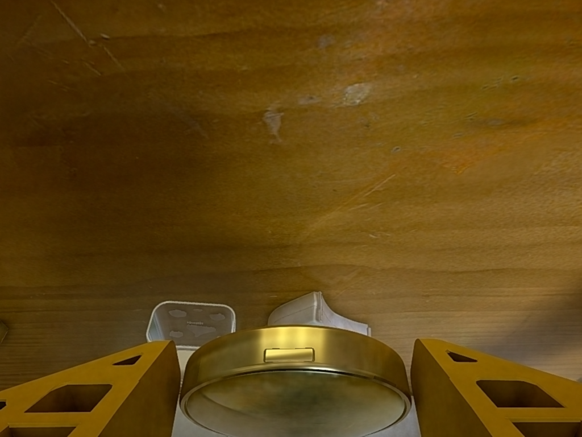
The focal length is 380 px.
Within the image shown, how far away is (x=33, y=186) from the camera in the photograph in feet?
0.561

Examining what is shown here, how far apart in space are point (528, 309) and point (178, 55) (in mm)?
243

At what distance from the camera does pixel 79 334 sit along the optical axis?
0.270 meters

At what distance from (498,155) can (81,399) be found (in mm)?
160

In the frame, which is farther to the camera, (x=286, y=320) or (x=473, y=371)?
(x=286, y=320)

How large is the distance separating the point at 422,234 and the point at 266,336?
13.4cm

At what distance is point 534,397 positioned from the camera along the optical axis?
0.069 m

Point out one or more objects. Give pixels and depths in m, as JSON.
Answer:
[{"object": "round gold tin", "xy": [286, 364], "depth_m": 0.073}]

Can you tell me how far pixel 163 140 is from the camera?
0.499 feet

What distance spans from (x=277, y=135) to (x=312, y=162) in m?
0.020

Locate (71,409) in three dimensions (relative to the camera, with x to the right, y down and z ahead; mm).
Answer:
(-42, 36, 73)

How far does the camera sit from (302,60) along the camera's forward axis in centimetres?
12.8

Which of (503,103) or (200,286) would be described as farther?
(200,286)

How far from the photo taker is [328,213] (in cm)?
18.0

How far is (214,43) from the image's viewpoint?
0.410 ft

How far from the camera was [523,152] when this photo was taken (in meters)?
0.154

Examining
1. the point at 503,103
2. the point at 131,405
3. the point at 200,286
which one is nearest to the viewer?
the point at 131,405

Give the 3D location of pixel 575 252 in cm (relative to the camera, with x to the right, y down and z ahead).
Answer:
(14.7, 1.8, 19.9)
